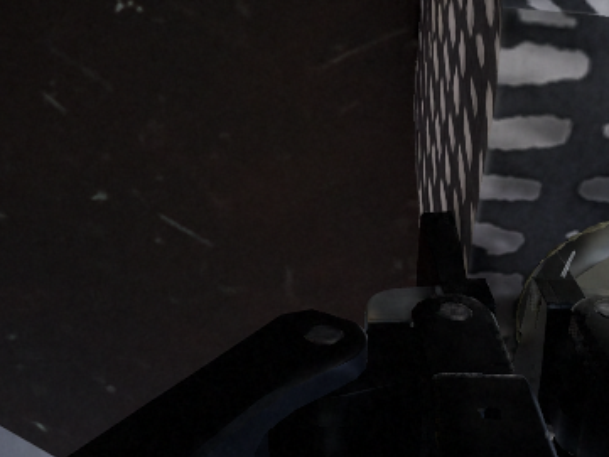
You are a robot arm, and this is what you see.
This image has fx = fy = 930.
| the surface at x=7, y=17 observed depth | 27.7 cm |
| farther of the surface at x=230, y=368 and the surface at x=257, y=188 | the surface at x=257, y=188 |
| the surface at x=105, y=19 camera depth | 27.4 cm |
